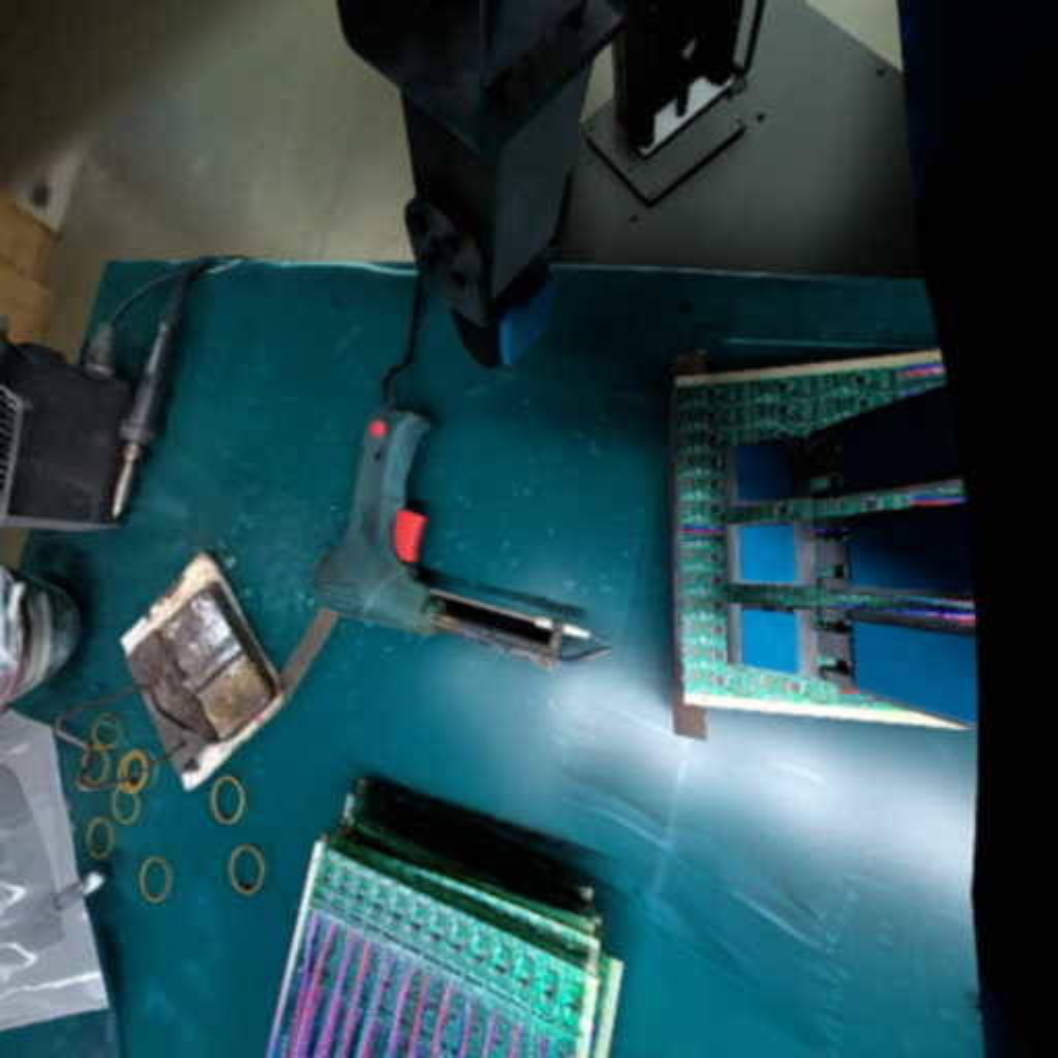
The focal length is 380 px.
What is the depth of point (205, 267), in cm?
37.0
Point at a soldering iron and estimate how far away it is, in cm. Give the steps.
Position in the image: (153, 372)
Opposite edges: (123, 507), (166, 303)
Size in pixels = √((166 - 123)² + (507 - 303)²) = 208 px
Physical size ≈ 19.3 cm
Depth = focal length · physical size / size in pixels = 380 · 19.3 / 208 = 35.3 cm
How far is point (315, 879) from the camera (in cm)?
21.7
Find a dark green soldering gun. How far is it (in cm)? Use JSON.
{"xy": [360, 561], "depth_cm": 24.5}
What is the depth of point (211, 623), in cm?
29.9
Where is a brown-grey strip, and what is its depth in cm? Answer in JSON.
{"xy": [319, 627], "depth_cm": 28.7}
